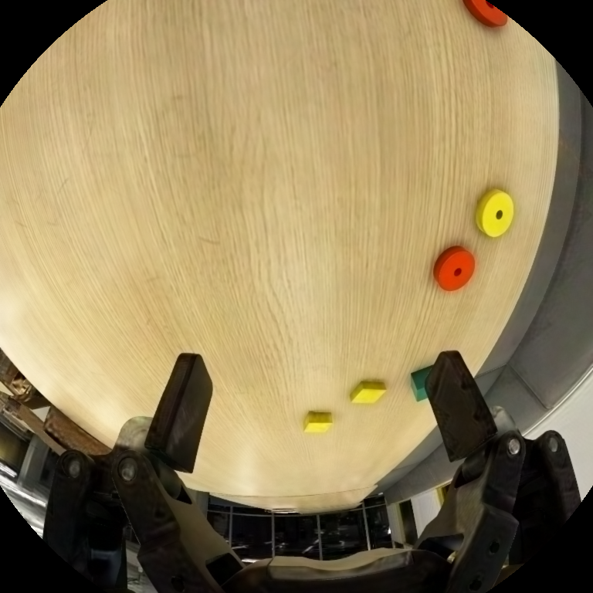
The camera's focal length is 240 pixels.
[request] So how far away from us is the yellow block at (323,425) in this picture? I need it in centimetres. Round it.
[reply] Roughly 28 centimetres from the viewpoint.
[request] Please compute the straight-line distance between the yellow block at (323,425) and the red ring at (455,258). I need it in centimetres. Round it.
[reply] It comes to 25 centimetres.
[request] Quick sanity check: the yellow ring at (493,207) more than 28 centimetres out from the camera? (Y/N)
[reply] N
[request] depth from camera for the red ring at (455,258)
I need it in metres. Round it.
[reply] Somewhere near 0.15 metres.
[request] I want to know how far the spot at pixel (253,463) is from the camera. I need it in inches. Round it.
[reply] Approximately 18 inches.
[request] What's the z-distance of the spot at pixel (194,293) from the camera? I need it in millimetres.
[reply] Roughly 171 millimetres from the viewpoint.
